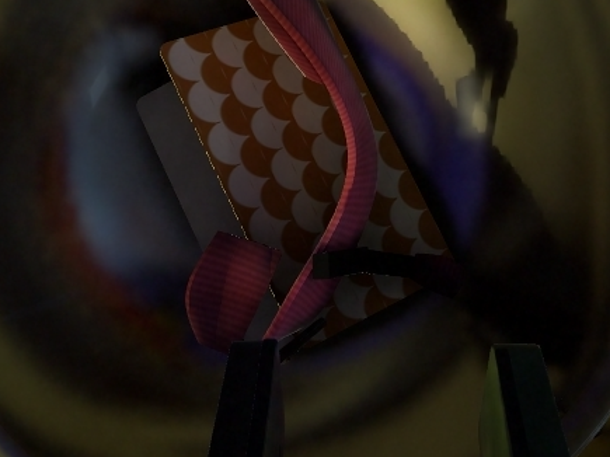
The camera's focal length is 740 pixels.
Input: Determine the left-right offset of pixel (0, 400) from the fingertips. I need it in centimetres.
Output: That's 9.3cm left.
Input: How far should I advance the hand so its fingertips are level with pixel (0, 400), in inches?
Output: About 1.8in.
